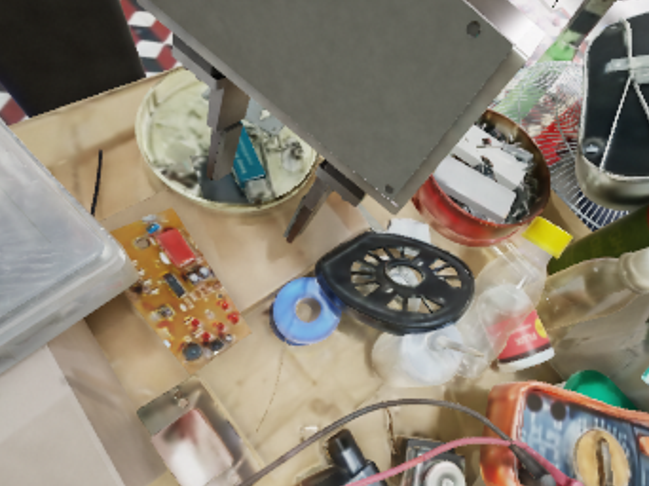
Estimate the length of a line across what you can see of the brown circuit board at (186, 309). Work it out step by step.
Physical size ≈ 12.0 cm
Opposite edges: (131, 224), (217, 356)
Size in pixels = √((217 − 131)² + (356 − 224)²) = 158 px
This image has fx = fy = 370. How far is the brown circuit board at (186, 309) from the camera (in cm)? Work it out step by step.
Depth = focal length × physical size ÷ size in pixels = 370 × 12.0 ÷ 158 = 28.1 cm
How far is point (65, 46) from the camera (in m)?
0.442
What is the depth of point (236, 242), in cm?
29.8
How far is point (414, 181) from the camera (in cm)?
15.7
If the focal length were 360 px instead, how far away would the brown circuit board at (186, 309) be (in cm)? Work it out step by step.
Depth = focal length × physical size ÷ size in pixels = 360 × 12.0 ÷ 158 = 27.3 cm
